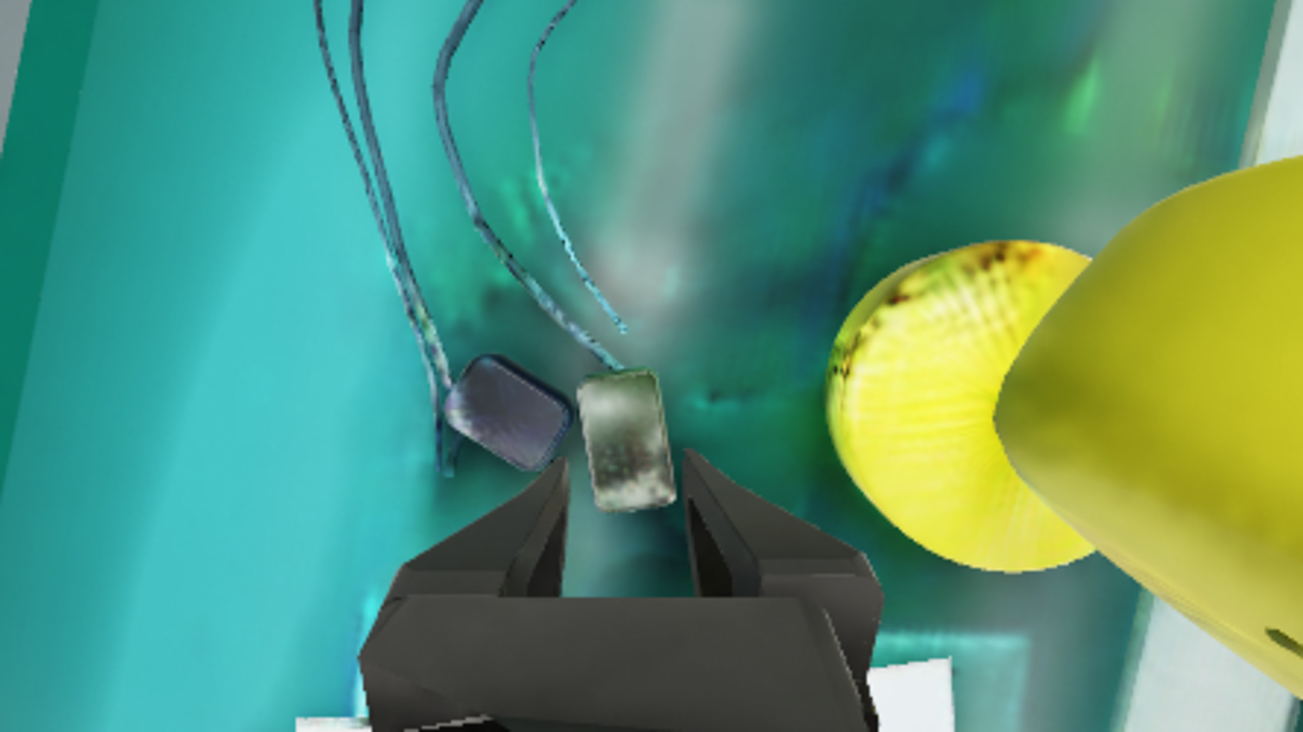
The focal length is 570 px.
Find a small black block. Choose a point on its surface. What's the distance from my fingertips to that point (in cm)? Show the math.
Where the fingertips would meet: at (626, 474), depth ≈ 17.0 cm
Small black block: at (534, 423), depth ≈ 17.6 cm
Ahead = object depth - fingertip depth = 17.6 - 17.0 = 0.6 cm
Right of the fingertips ≈ -2.8 cm
Down from the fingertips ≈ -1.3 cm
Total distance = √(ahead² + right² + down²) = √(0.6² + (-2.8)² + (-1.3)²) = 3.1 cm
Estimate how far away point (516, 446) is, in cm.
17.6
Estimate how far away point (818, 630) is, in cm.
8.4
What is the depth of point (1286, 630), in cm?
7.5
